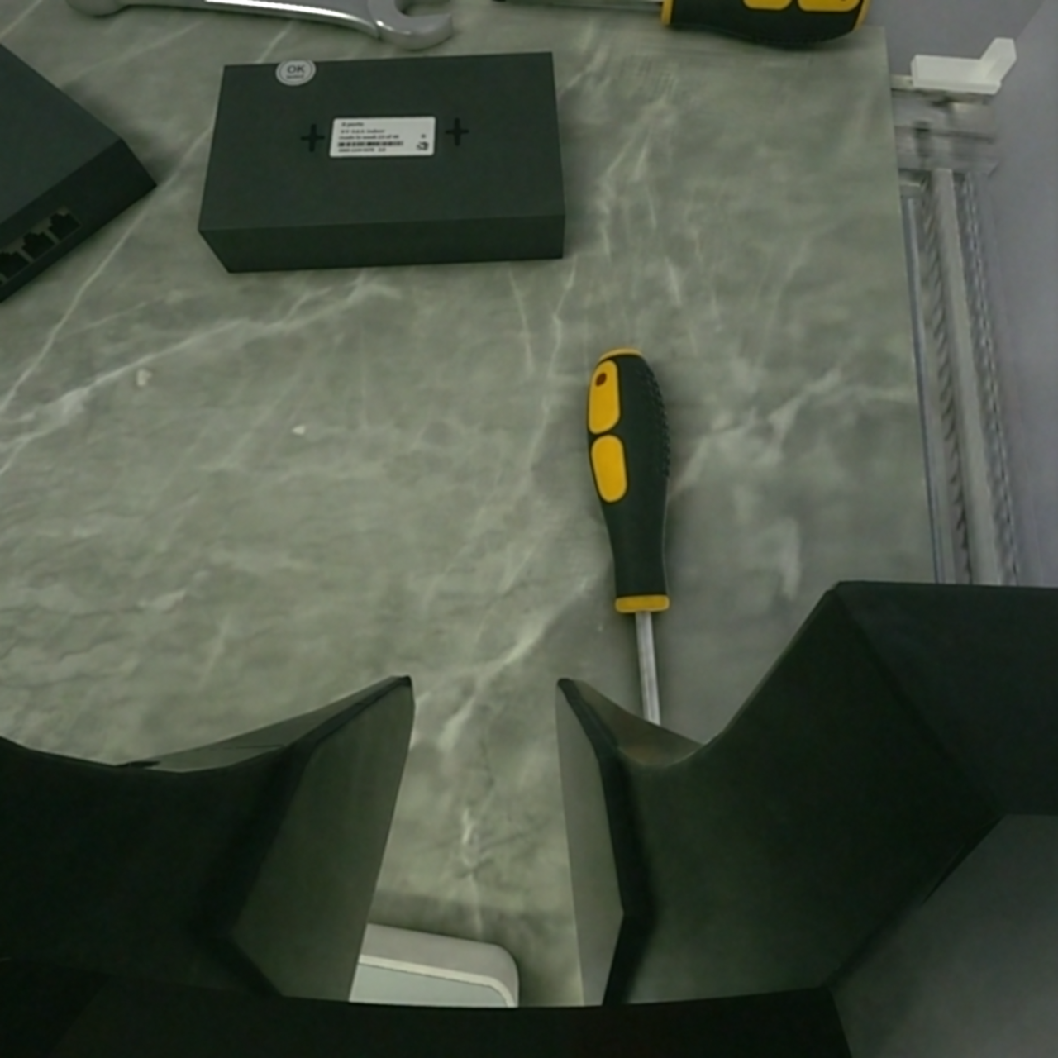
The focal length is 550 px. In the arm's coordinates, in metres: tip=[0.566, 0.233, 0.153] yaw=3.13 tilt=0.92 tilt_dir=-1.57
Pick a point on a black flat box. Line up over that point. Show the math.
Black flat box: pixel (464, 119)
Where the gripper would land: (504, 678)
Error right in the image ≈ -0.020 m
Error up in the image ≈ 0.245 m
Image right, in the arm's axes = (cos(yaw), sin(yaw)) = (cos(3.13), sin(3.13)) = (-1.000, 0.012)
Image up, in the arm's axes = (-sin(yaw), cos(yaw)) = (-0.012, -1.000)
Move = error right × image right + error up × image up = -0.020 × (-1.000, 0.012) + 0.245 × (-0.012, -1.000) = (0.017, -0.245) m
Target = tip + move = (0.566, 0.233) + (0.017, -0.245) = (0.583, -0.012) m
Distance to move = √(0.017² + (-0.245)²) = 0.246 m
Lined up already (within 0.02 m)? 0.246 ≥ 0.02, so no
